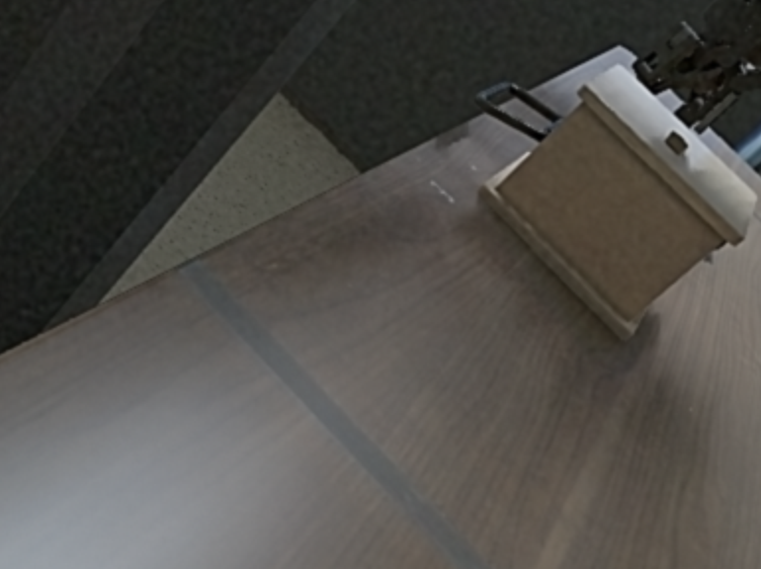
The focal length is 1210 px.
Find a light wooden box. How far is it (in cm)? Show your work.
Pixel: (639, 214)
Edges: (552, 130), (690, 268)
Size in pixels = sqrt((690 - 552)^2 + (268 - 130)^2) = 195 px
True size ≈ 13.4 cm
Depth = focal length * true size / size in pixels = 1210 * 13.4 / 195 = 83.1 cm
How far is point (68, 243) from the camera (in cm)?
147.0
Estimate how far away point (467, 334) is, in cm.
70.3
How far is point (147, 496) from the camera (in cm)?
43.7
